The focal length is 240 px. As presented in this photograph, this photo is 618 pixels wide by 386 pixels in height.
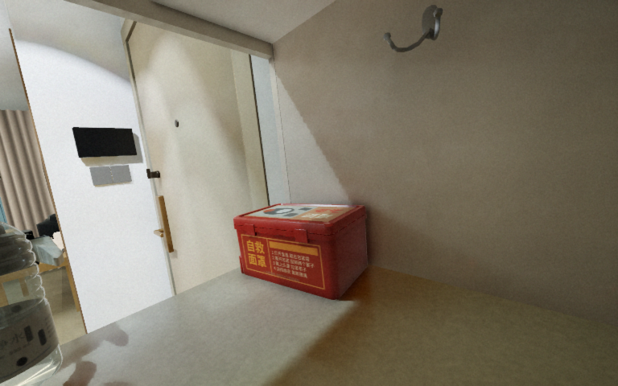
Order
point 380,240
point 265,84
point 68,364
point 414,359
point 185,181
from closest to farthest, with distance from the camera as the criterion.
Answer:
point 414,359
point 68,364
point 380,240
point 265,84
point 185,181

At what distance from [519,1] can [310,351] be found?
0.399 metres

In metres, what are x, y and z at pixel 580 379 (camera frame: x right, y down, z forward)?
(0.206, 0.141, 0.179)

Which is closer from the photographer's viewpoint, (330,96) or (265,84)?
(330,96)

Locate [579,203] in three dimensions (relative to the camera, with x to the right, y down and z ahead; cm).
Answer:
(25.9, 1.0, 22.5)

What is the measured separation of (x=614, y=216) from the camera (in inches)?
8.36

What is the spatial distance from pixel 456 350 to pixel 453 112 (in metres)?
0.253

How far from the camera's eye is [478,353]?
0.210m

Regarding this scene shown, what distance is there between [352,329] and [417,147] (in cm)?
23.9

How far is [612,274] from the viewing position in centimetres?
21.9

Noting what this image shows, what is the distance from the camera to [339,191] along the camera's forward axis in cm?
41.9

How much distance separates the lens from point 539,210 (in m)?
0.245

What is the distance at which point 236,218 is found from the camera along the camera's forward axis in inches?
15.49

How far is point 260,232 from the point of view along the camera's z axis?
36.3cm

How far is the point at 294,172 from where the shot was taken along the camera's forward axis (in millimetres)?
492

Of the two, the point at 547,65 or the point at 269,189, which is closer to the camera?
the point at 547,65

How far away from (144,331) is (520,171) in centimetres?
46.9
